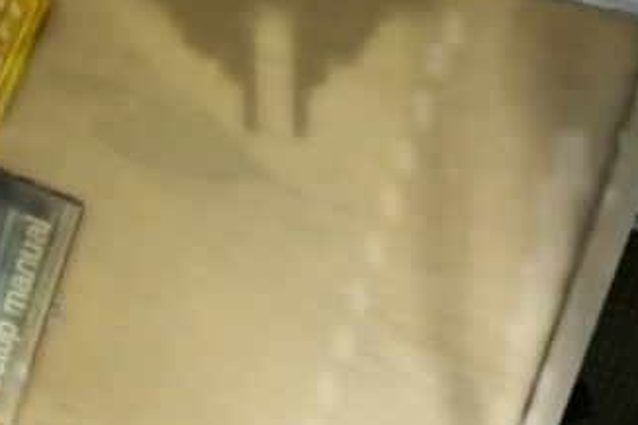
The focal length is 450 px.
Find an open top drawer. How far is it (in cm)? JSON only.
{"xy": [406, 161], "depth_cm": 25.3}
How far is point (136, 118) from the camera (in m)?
0.266
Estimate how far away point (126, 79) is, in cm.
26.3
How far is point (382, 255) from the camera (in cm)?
26.1
